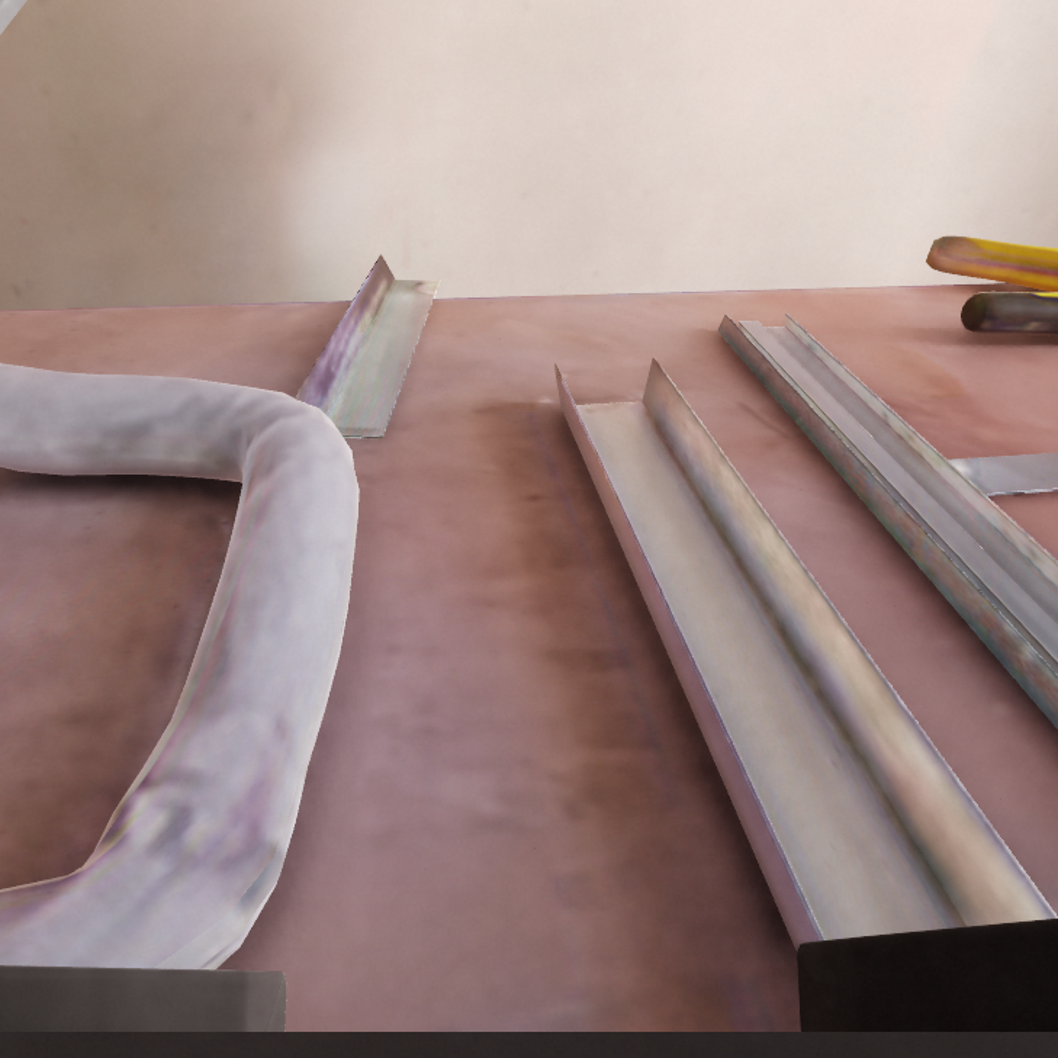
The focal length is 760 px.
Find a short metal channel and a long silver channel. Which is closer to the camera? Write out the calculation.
Short metal channel: at (373, 321), depth: about 44.1 cm
Long silver channel: at (826, 768), depth: about 19.9 cm
Comparison: 19.9 < 44.1
Answer: long silver channel
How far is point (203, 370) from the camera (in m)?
0.394
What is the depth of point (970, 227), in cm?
111.2
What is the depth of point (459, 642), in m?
0.239
